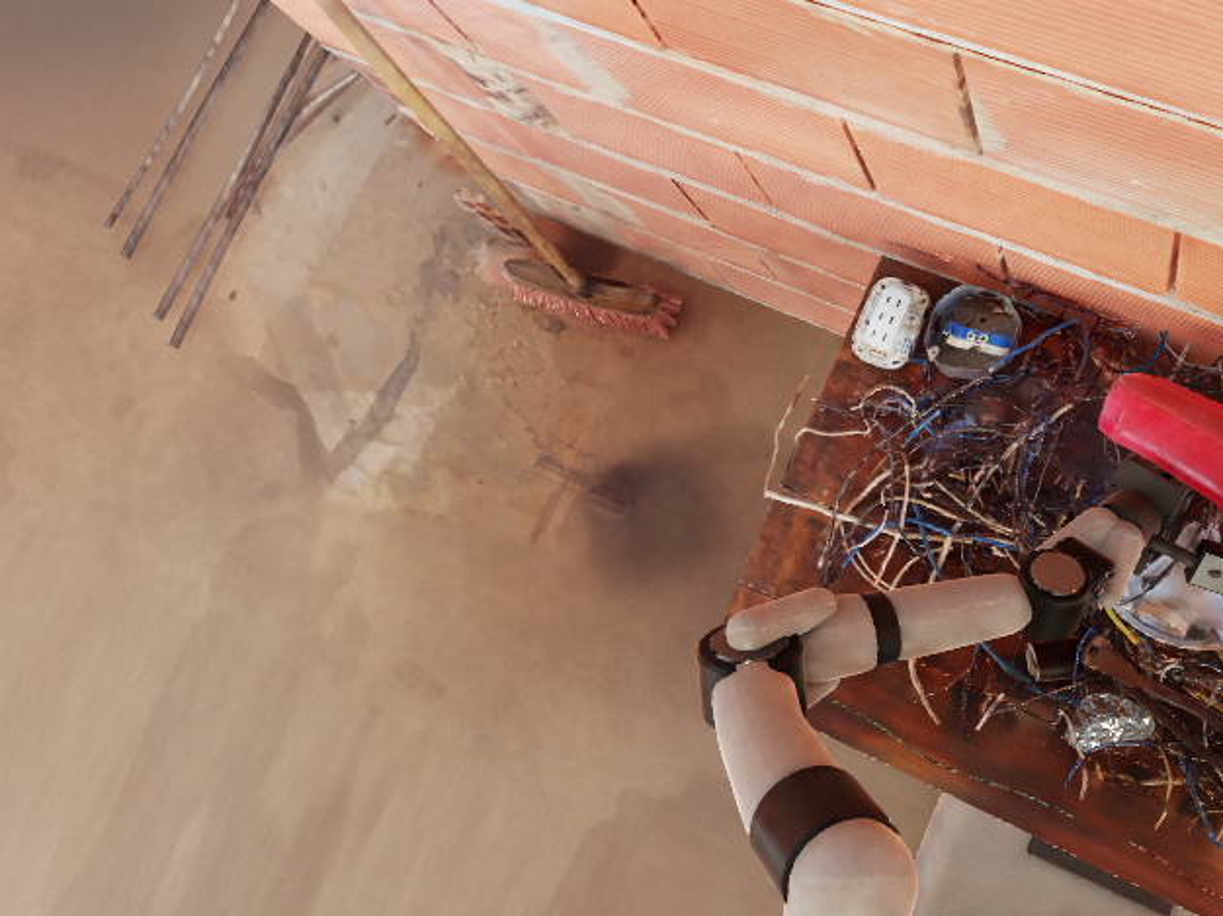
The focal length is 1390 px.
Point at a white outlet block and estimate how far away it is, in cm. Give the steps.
Location: (884, 329)
Endpoints: (875, 365), (906, 281)
Size in the image = √((906 - 875)² + (365 - 281)²) = 90 px
Real size ≈ 9.7 cm
Distance = focal length × real size / size in the image = 1390 × 9.7 / 90 = 149.8 cm
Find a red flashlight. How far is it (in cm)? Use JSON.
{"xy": [1214, 442], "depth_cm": 128.5}
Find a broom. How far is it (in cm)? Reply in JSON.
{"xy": [592, 305], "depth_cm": 239.1}
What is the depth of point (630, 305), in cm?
235.5
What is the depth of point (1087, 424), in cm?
143.6
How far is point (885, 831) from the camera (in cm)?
89.3
